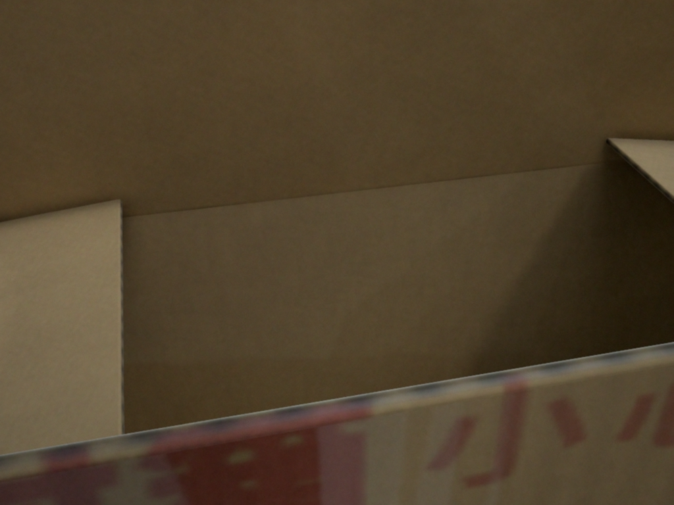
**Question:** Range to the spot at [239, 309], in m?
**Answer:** 0.350 m.

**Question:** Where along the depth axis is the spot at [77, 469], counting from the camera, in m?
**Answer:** 0.074 m.

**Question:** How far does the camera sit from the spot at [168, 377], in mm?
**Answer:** 366 mm.

